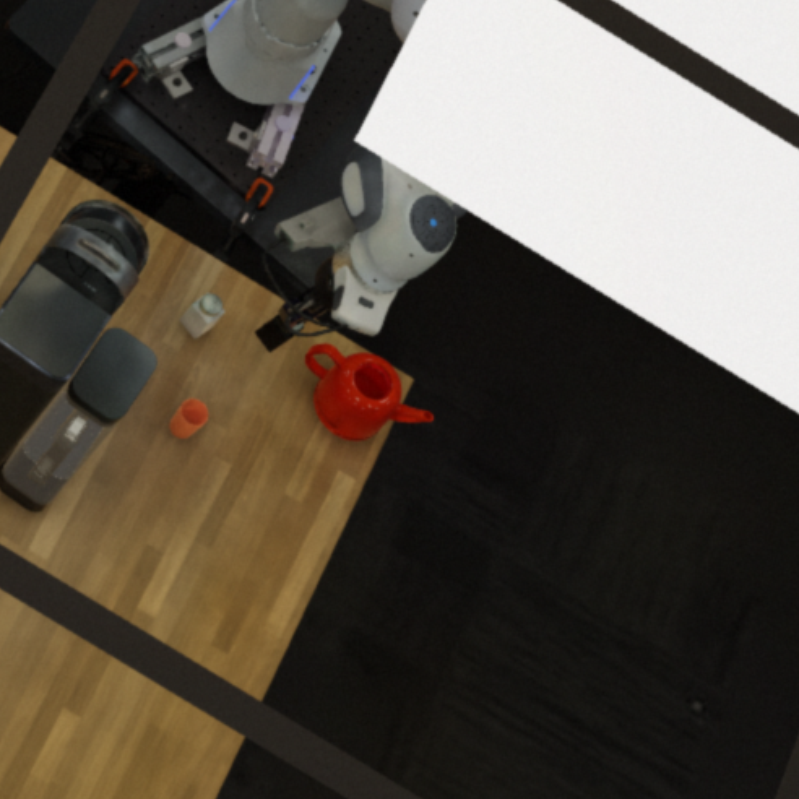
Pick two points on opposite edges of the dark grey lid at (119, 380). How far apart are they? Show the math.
True size ≈ 7.9 cm
Edge pixels: (86, 358), (139, 393)
Apparent size = √((139 - 86)² + (393 - 358)²) = 64 px
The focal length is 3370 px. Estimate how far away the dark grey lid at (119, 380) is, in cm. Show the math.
Depth = focal length × true size / apparent size = 3370 × 7.9 / 64 = 416.0 cm
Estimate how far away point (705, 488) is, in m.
5.674
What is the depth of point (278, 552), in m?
4.497
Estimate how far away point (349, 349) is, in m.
4.676
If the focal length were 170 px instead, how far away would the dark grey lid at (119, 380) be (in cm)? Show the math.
Depth = focal length × true size / apparent size = 170 × 7.9 / 64 = 21.0 cm
